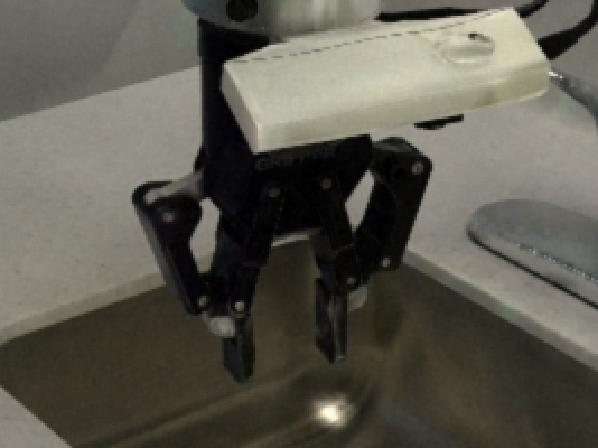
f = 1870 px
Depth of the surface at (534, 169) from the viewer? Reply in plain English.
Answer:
In this image, the depth of the surface at (534, 169) is roughly 47.1 inches.
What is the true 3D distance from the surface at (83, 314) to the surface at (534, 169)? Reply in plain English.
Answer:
The surface at (534, 169) lies at a distance from the surface at (83, 314) of about 12.3 inches.
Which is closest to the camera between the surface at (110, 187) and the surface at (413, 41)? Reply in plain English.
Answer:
Between the surface at (110, 187) and the surface at (413, 41), the one closer to the camera is the surface at (413, 41).
